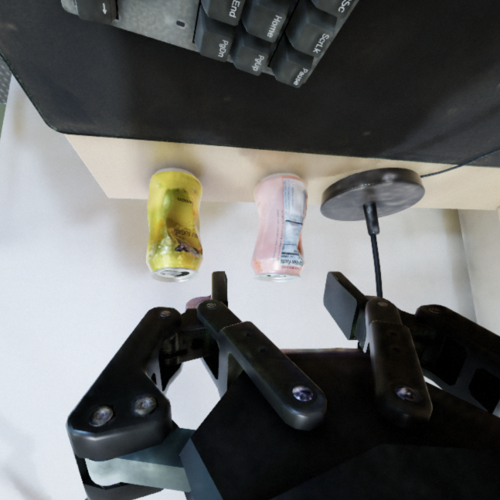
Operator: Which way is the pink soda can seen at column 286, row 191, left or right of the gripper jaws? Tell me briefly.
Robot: Right, I think.
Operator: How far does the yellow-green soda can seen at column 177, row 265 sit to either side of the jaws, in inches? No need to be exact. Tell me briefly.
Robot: 3 inches left or so.
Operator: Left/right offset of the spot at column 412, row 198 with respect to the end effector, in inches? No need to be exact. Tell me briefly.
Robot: 8 inches right.
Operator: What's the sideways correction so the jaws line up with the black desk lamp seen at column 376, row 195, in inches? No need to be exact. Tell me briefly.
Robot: 6 inches right to line up with the black desk lamp seen at column 376, row 195.
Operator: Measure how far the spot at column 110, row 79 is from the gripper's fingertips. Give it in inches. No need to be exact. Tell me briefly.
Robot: The gap is 7 inches.
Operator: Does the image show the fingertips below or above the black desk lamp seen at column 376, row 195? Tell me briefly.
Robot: The fingertips appear below the black desk lamp seen at column 376, row 195 in the image.
